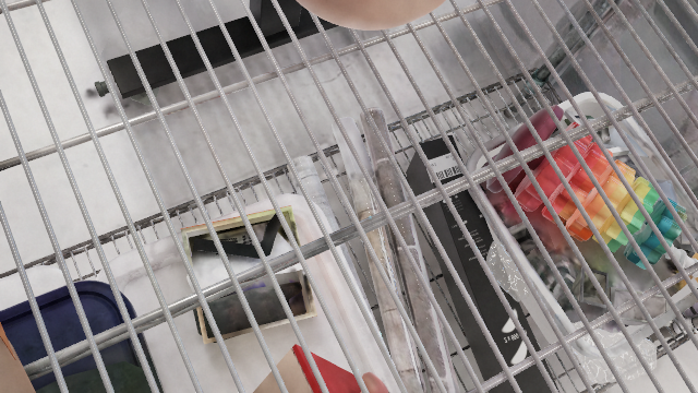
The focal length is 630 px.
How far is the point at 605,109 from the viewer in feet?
1.453

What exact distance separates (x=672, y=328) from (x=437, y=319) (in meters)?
0.459

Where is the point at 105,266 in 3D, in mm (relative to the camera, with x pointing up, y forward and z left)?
(-39, 347, 133)

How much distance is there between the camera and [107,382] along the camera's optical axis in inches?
12.87

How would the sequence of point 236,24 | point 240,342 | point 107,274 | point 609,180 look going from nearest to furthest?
1. point 107,274
2. point 240,342
3. point 609,180
4. point 236,24

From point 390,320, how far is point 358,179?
227mm

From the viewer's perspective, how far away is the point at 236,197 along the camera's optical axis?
1.228 ft

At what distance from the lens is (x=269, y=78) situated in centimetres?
41.1

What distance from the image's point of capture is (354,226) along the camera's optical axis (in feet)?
1.258

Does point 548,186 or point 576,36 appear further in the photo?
point 576,36

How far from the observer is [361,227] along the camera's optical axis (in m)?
0.381

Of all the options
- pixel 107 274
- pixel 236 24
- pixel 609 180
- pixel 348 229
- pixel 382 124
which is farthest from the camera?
pixel 236 24

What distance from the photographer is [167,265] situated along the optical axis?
2.530 ft

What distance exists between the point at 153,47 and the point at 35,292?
53.9cm

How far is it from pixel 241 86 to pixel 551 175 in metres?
0.563

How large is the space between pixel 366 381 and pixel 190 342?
31.1cm

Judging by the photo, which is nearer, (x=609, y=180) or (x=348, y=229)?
(x=348, y=229)

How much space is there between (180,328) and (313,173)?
0.334 metres

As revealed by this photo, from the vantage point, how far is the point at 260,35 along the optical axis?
417 mm

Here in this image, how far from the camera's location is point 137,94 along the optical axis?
1.137 m

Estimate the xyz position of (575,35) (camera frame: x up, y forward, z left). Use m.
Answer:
(0.264, 1.040, -0.371)

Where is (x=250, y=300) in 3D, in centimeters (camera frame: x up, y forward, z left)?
(-11.9, 72.3, 11.2)
